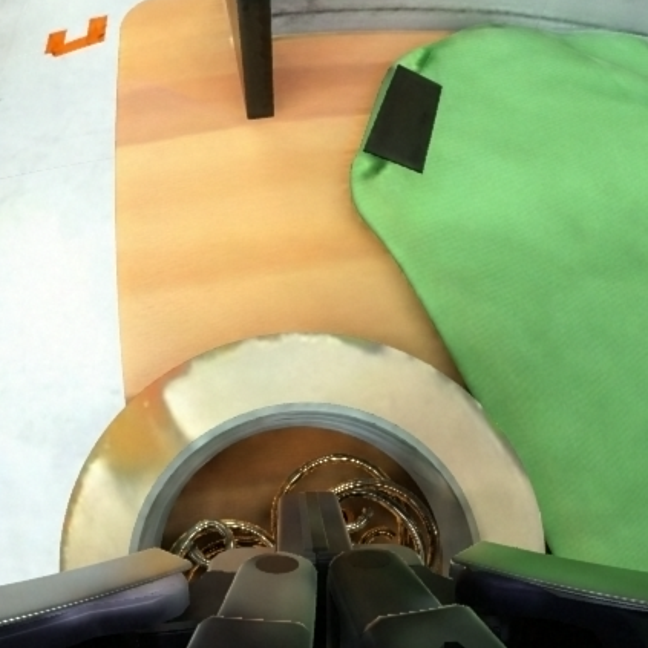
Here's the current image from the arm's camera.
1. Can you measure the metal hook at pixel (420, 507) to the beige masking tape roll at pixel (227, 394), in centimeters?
5.5
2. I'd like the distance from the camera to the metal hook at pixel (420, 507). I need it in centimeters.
11.7
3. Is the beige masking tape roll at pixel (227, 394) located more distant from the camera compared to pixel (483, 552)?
yes
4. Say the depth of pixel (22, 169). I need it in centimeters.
81.7
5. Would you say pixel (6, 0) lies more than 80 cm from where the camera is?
yes
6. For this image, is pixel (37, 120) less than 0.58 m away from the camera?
no
